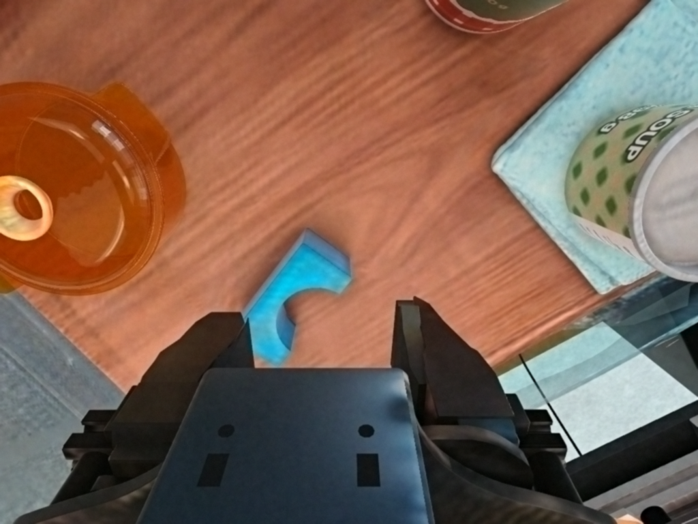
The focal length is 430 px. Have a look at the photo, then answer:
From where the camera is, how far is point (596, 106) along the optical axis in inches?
7.88

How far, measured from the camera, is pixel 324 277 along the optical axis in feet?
0.66

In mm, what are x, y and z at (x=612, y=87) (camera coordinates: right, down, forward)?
(121, -80, 198)

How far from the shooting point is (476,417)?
0.265 feet

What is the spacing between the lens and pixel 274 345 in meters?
0.21

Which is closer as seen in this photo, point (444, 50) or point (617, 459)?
point (444, 50)

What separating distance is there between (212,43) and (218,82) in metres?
0.02

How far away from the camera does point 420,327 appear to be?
0.357 feet

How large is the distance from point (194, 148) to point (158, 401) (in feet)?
0.51

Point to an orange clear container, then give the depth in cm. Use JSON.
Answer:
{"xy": [161, 137], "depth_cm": 17.2}

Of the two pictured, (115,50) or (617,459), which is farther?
(617,459)

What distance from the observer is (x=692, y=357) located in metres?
0.52

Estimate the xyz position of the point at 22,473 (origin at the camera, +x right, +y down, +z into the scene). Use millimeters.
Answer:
(-204, 132, 268)

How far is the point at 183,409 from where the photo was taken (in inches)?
3.29

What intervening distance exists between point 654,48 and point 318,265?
0.18m

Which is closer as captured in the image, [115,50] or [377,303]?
[115,50]

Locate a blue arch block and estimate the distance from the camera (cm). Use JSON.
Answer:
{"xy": [297, 271], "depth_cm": 20.1}

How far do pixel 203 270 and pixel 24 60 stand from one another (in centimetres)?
12.4

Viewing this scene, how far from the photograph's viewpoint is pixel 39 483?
0.897 feet
